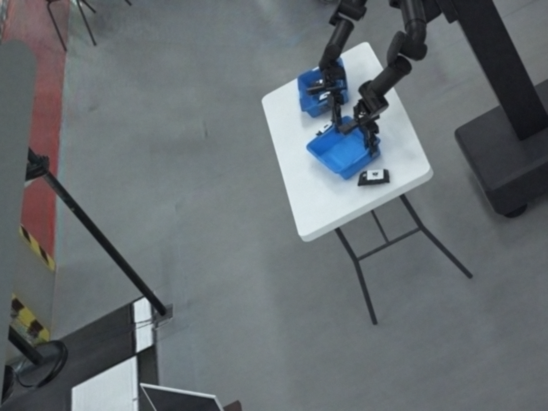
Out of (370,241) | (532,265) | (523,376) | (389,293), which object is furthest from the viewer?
(370,241)

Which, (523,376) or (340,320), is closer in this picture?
(523,376)

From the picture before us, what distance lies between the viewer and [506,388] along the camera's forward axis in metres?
4.116

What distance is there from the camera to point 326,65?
14.770 feet

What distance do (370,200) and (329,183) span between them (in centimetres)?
27.5

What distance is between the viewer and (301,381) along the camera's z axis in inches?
185.01

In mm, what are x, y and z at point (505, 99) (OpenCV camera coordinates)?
(1029, -469, 4596)

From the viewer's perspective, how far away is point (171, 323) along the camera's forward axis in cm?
548.0

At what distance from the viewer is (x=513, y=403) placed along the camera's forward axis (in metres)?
4.046

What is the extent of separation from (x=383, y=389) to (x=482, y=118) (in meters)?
1.445

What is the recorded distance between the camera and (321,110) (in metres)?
4.747

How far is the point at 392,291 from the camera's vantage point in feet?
15.859

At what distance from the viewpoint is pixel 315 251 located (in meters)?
5.325

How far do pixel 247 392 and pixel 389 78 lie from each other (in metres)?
1.720

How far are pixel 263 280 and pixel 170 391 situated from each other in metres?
2.167

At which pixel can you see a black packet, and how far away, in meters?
[376, 175], 4.183 meters

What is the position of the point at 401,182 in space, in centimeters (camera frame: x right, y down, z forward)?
(51.0, -9.3, 412.8)

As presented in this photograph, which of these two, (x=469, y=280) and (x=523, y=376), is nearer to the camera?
(x=523, y=376)
